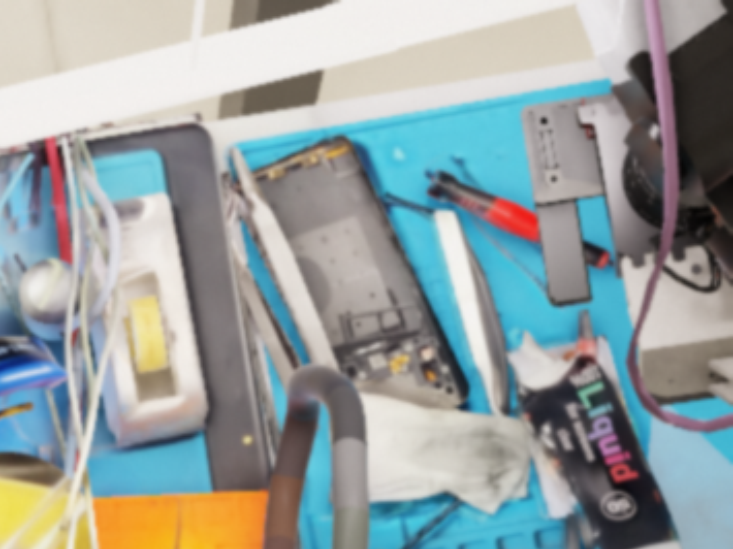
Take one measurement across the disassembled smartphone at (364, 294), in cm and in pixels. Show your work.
Physical span ≈ 15.5 cm
Edge pixels: (295, 151), (418, 406)
Span in the image = √((418 − 295)² + (406 − 151)²) = 283 px
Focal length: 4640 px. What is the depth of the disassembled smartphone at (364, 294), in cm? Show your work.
Depth = focal length × physical span ÷ span in the image = 4640 × 15.5 ÷ 283 = 254.1 cm
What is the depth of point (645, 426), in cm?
251.8
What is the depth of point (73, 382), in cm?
236.5
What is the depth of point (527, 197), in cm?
253.3
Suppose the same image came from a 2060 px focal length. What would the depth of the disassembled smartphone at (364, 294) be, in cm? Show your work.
Depth = focal length × physical span ÷ span in the image = 2060 × 15.5 ÷ 283 = 112.8 cm
